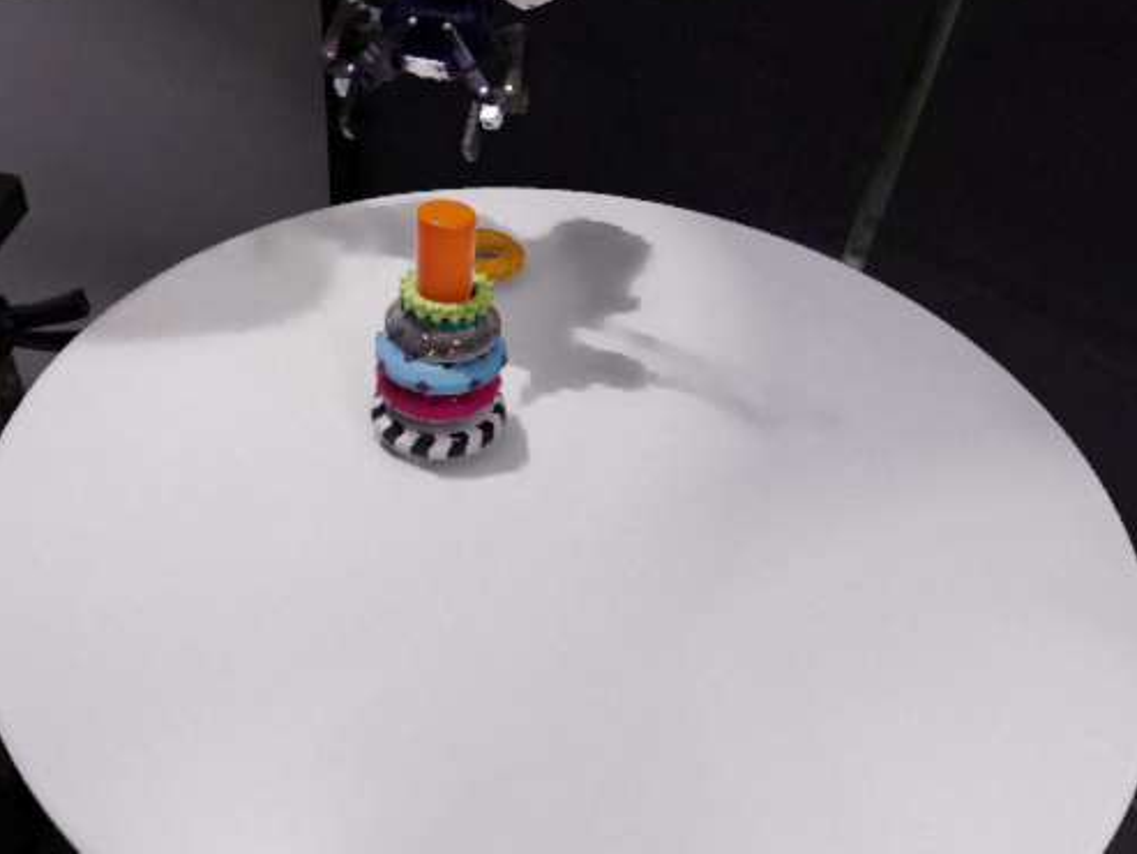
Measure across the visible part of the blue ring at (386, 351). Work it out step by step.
Physical size ≈ 9.1 cm
Edge pixels: (376, 359), (502, 366)
Size in pixels = √((502 − 376)² + (366 − 359)²) = 126 px
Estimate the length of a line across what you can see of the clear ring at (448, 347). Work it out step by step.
Physical size ≈ 7.9 cm
Edge pixels: (385, 327), (497, 338)
Size in pixels = √((497 − 385)² + (338 − 327)²) = 113 px
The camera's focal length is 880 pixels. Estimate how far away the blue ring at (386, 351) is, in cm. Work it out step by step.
Depth = focal length × physical size / size in pixels = 880 × 9.1 / 126 = 63.6 cm
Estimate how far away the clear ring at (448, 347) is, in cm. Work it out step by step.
Depth = focal length × physical size / size in pixels = 880 × 7.9 / 113 = 61.5 cm
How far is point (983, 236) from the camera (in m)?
1.529
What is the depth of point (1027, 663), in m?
0.647
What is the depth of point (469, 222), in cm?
60.4
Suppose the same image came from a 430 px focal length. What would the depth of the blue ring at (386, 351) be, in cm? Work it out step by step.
Depth = focal length × physical size / size in pixels = 430 × 9.1 / 126 = 31.1 cm
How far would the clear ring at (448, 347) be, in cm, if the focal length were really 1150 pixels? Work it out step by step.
Depth = focal length × physical size / size in pixels = 1150 × 7.9 / 113 = 80.4 cm
